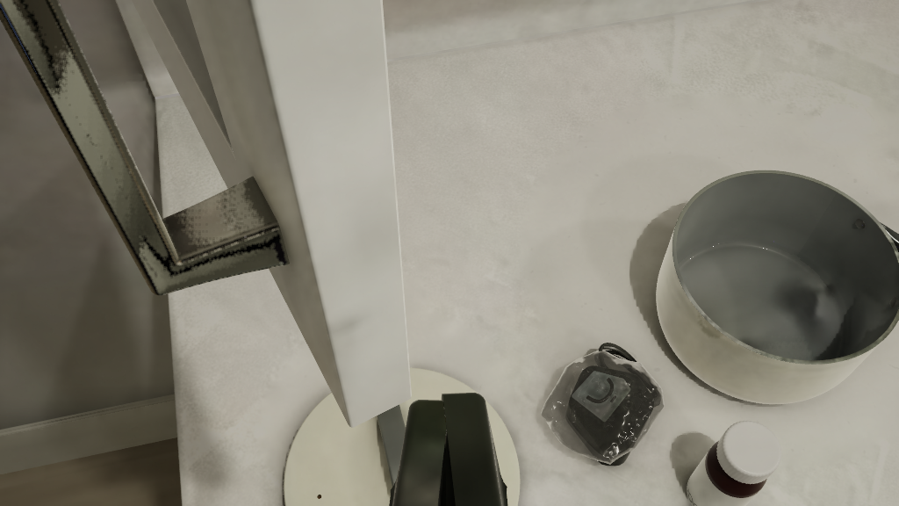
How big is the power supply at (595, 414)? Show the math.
Real size ≈ 10.0 cm
Edges: (569, 449), (636, 360)
Size in the image = √((636 − 569)² + (449 − 360)²) = 111 px
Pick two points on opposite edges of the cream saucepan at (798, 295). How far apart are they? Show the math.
Real size ≈ 20.0 cm
Edges: (666, 250), (893, 329)
Size in the image = √((893 − 666)² + (329 − 250)²) = 240 px
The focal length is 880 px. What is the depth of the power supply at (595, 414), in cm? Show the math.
Depth = focal length × real size / size in the image = 880 × 10.0 / 111 = 79.3 cm
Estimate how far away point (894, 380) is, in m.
0.82
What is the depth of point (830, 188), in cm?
80.8
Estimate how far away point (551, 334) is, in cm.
84.7
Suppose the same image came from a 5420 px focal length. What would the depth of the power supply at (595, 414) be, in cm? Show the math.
Depth = focal length × real size / size in the image = 5420 × 10.0 / 111 = 488.3 cm
